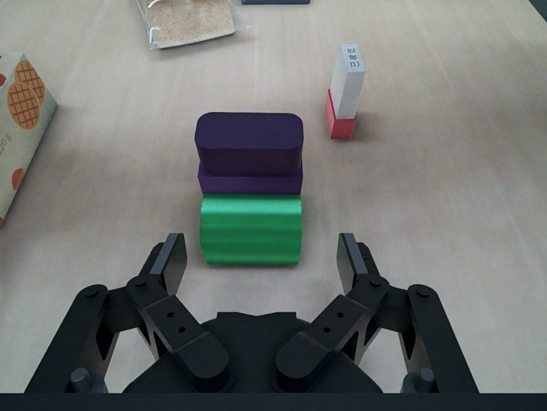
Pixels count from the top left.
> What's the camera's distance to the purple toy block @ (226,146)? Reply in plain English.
The distance between the lens and the purple toy block @ (226,146) is 181 mm.
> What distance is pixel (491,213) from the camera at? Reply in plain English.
Relative to the camera, pixel (491,213) sits at a depth of 254 mm.
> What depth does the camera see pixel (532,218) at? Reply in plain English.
The z-distance from the camera to pixel (532,218) is 253 mm.
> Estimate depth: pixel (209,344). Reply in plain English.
From the lens, pixel (209,344) is about 109 mm away.
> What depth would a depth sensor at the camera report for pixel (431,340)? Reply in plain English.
In camera coordinates, pixel (431,340) has a depth of 119 mm.
